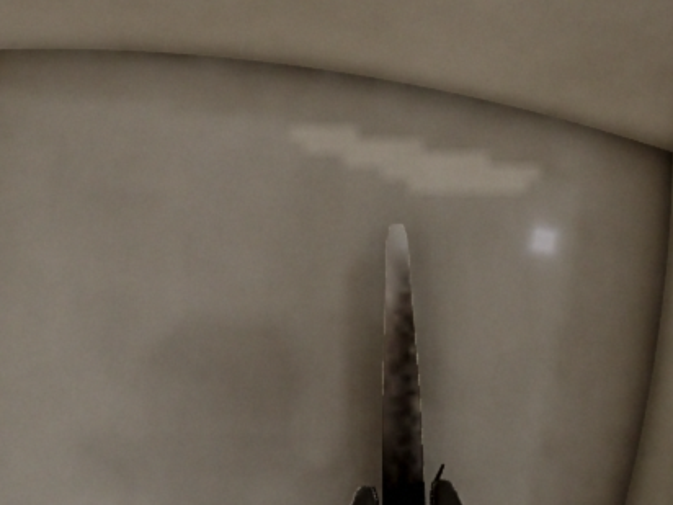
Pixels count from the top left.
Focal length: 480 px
- the point at (650, 4) range from camera: 68 millimetres.
- the point at (642, 504) z distance from camera: 103 millimetres.
- Euclidean distance the point at (650, 4) to the point at (450, 71): 59 millimetres.
- range to the point at (134, 93): 144 millimetres.
